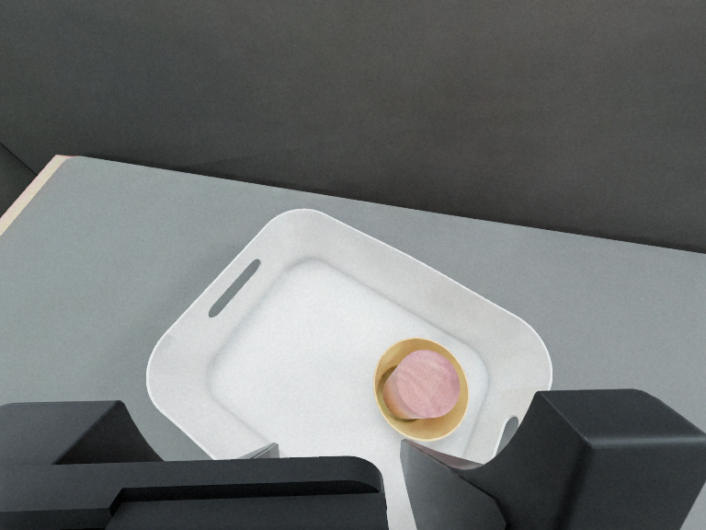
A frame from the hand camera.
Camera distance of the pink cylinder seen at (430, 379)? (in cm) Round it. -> 20 centimetres
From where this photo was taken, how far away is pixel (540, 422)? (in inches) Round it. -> 2 inches
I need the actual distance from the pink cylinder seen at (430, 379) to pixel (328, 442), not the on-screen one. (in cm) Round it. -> 14 centimetres
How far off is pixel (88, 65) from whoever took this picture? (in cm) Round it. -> 34 centimetres
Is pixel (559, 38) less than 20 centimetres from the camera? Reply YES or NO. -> NO
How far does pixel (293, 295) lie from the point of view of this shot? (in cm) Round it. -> 35 centimetres
